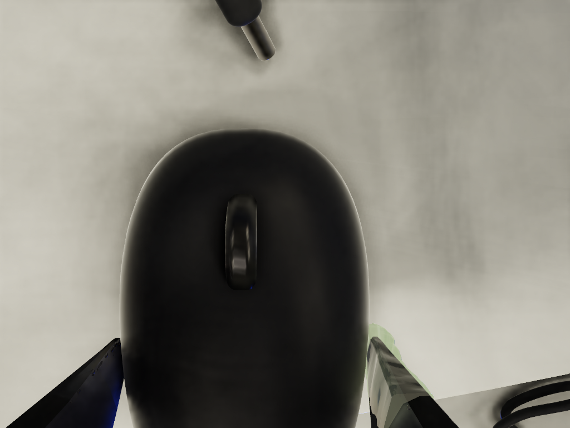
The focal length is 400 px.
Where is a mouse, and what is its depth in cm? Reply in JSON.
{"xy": [215, 292], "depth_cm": 8.1}
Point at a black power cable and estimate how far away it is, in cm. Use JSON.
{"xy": [263, 45], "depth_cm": 9.5}
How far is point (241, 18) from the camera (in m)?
0.09
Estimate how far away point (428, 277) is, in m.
0.12
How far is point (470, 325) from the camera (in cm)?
13.1
